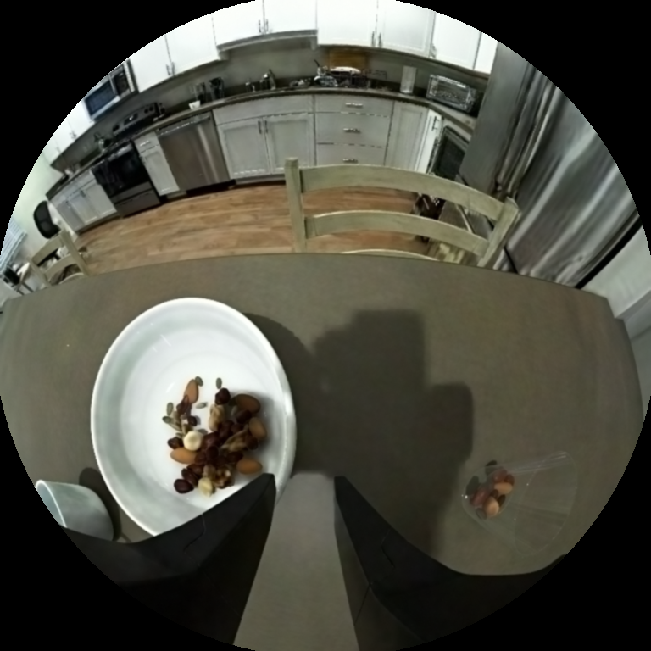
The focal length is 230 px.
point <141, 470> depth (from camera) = 0.11 metres
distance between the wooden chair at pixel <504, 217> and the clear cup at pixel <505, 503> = 0.47 metres
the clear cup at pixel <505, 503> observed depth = 0.08 metres
